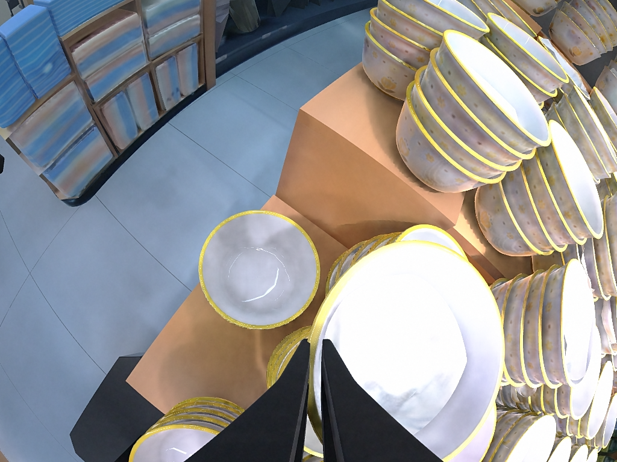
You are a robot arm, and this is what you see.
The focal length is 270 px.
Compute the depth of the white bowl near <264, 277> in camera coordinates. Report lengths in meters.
0.306
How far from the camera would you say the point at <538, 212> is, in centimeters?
16.8
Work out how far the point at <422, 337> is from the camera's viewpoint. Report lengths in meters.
0.156
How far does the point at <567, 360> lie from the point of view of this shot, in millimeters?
154
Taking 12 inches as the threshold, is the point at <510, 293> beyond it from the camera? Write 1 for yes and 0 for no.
0
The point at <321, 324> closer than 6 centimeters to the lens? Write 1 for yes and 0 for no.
0
